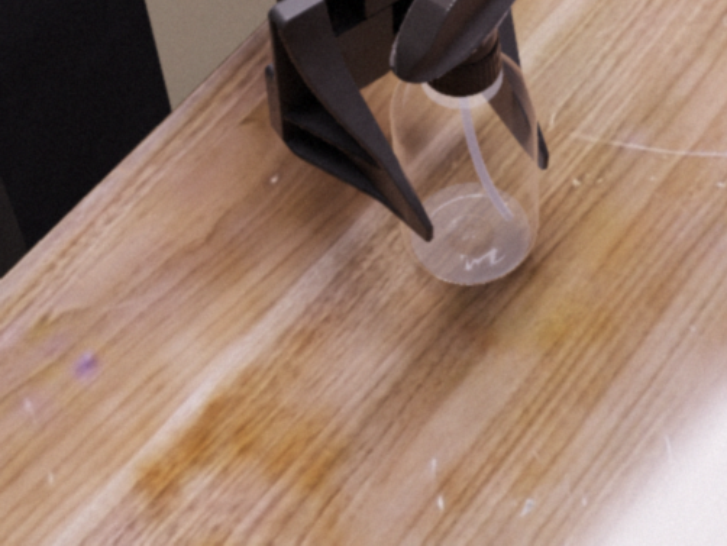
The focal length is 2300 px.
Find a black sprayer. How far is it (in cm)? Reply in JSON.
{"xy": [469, 3], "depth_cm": 86.9}
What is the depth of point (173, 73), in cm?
216.0
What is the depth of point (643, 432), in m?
0.962
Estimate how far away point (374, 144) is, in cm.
93.8
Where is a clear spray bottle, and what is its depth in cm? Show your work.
Position in the image: (488, 191)
Endpoints: (405, 176), (537, 163)
Apparent size = √((537 − 405)² + (176 − 163)²) = 133 px
True size ≈ 5.5 cm
Distance from the camera = focal length × true size / apparent size = 2300 × 5.5 / 133 = 95.1 cm
